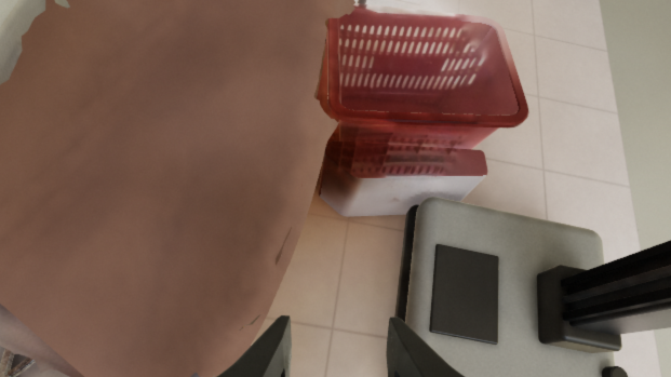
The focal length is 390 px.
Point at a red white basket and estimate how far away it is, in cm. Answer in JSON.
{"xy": [389, 189], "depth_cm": 95.3}
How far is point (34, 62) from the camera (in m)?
0.172
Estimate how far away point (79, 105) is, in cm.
19.2
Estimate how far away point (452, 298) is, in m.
0.839
